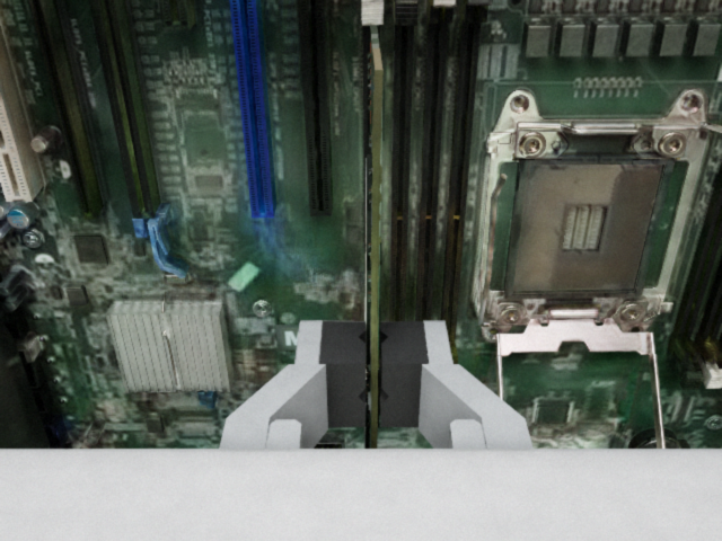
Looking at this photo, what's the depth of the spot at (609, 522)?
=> roughly 98 millimetres
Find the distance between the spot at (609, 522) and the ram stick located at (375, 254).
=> roughly 59 millimetres
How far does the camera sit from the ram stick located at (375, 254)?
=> roughly 130 millimetres
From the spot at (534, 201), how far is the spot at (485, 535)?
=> roughly 171 millimetres
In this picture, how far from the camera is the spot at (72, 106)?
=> roughly 225 millimetres
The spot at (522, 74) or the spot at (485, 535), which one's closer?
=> the spot at (485, 535)
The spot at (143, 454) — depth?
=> roughly 109 millimetres
